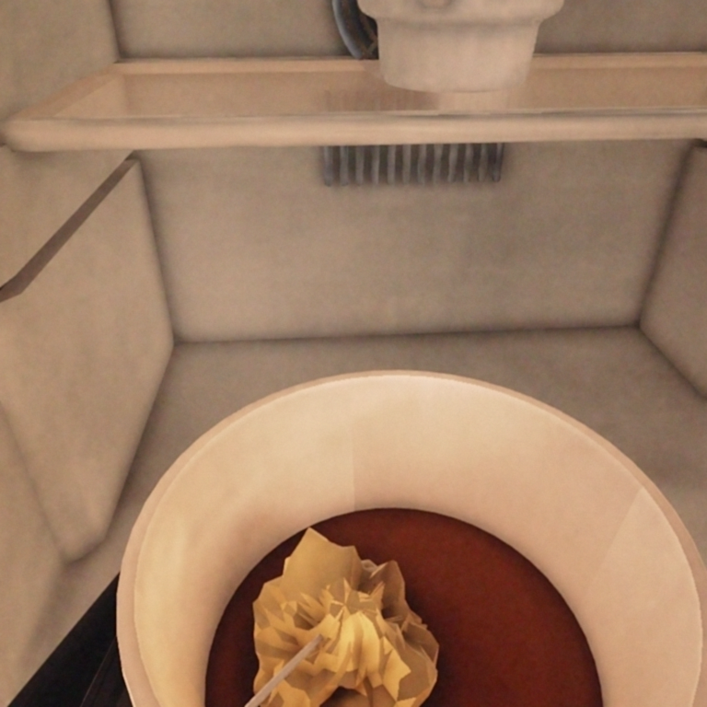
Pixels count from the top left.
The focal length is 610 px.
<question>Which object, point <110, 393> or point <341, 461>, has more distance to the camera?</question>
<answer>Point <110, 393>.</answer>
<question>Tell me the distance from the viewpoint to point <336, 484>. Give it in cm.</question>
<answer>12 centimetres.</answer>
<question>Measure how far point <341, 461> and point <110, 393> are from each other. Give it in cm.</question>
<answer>17 centimetres.</answer>
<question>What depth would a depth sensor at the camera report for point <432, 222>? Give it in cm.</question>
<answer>33 centimetres.</answer>
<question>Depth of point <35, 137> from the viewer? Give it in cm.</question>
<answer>18 centimetres.</answer>
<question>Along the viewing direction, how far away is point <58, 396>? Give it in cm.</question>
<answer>20 centimetres.</answer>
